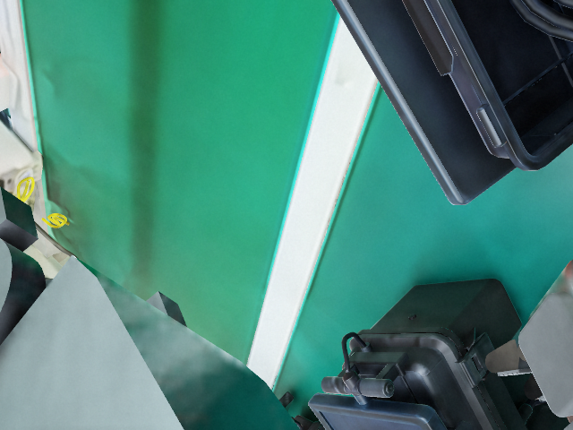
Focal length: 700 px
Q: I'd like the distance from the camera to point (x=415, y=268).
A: about 56.6 centimeters
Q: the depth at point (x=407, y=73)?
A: about 34.1 centimeters
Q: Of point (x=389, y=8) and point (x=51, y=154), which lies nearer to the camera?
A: point (x=389, y=8)
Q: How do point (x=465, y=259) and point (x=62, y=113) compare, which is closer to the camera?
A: point (x=465, y=259)
